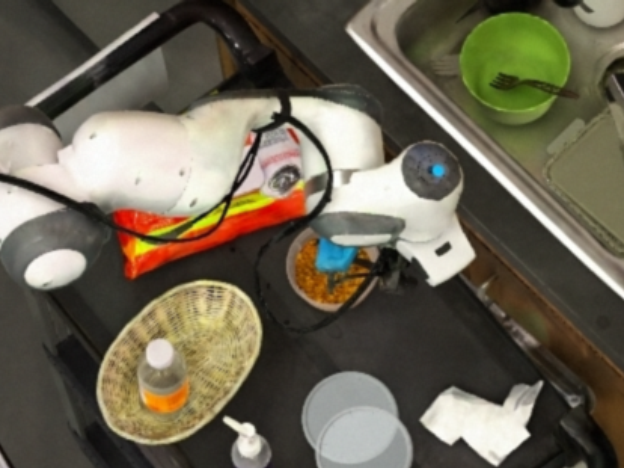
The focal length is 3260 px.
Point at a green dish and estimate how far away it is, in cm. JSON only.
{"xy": [520, 35], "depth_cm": 427.6}
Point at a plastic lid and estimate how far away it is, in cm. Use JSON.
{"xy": [347, 461], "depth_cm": 400.1}
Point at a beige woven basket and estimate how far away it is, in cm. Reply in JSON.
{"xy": [243, 364], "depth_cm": 402.5}
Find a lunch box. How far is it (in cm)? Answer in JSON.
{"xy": [591, 168], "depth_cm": 424.5}
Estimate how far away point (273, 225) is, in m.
4.137
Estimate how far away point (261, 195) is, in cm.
410.5
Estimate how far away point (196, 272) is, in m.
4.117
